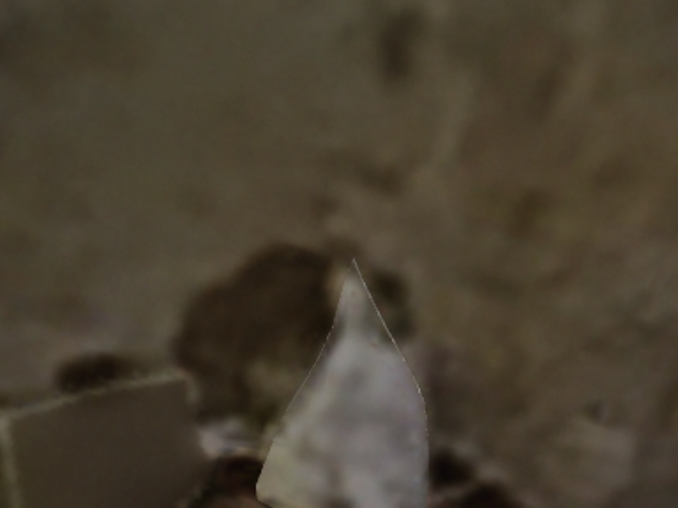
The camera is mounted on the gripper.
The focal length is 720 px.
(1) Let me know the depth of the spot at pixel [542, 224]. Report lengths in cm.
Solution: 11.8cm
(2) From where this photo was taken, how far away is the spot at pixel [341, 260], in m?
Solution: 0.120m
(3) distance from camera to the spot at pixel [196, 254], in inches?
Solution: 4.7in
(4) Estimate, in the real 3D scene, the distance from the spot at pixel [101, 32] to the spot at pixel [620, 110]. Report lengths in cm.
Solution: 8.1cm
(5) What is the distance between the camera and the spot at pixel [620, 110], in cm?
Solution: 11.3cm
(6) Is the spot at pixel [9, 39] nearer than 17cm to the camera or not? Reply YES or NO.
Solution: YES
